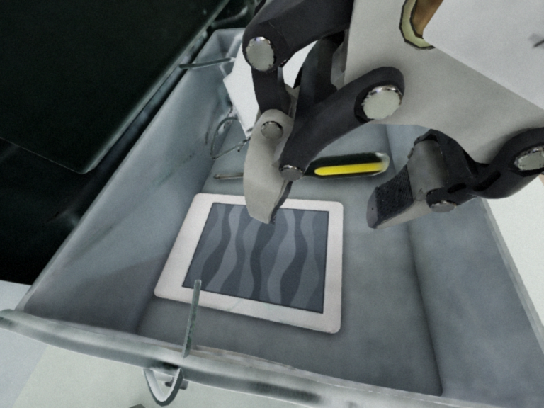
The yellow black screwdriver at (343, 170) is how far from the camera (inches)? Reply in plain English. Its depth is about 9 in.
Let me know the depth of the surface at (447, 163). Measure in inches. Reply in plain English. 3 in or so.
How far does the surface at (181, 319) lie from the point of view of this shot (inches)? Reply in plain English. Its depth is about 7 in.
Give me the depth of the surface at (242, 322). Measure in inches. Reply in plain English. Close to 7 in.
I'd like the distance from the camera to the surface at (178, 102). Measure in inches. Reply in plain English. The camera is 8 in from the surface at (178, 102).
